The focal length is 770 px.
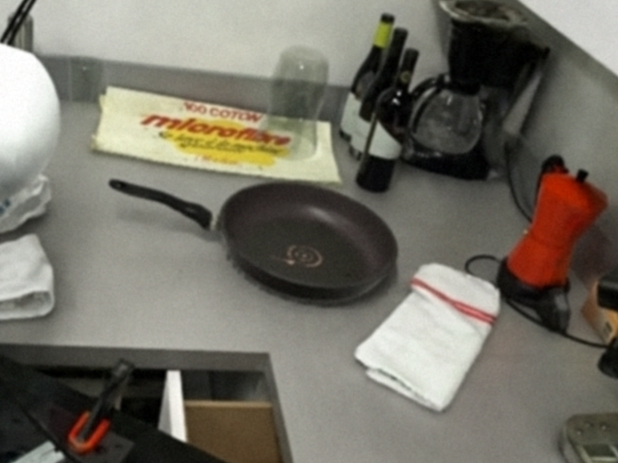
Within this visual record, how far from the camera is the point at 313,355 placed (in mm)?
1164

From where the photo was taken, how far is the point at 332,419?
41.98 inches

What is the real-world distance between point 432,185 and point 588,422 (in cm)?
68.5

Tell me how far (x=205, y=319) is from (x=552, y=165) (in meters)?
0.66

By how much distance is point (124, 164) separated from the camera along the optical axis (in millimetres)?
1500

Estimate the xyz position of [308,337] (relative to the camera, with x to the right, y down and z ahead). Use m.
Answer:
(-0.004, 0.161, 1.196)

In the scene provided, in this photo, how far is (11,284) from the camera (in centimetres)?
109.1

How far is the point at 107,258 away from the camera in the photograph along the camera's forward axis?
48.96 inches

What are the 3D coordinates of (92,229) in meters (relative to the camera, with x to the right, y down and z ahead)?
(-0.372, -0.003, 1.300)

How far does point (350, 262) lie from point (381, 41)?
0.56m

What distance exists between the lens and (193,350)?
3.661 ft

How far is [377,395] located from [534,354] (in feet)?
1.02

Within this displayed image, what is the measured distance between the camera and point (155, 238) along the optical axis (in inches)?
51.89

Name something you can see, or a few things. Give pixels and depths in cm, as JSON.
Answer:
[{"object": "transparent glass container", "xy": [279, 135], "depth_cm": 162.4}, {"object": "dark frying pan", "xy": [308, 232], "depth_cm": 143.2}, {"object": "cream printed cloth", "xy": [140, 124], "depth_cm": 163.4}, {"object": "black coffee maker", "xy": [514, 63], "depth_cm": 165.0}, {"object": "red moka pot", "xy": [568, 213], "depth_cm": 128.4}, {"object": "glass coffee carafe", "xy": [457, 124], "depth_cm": 170.3}]

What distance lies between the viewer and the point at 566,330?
1361 millimetres
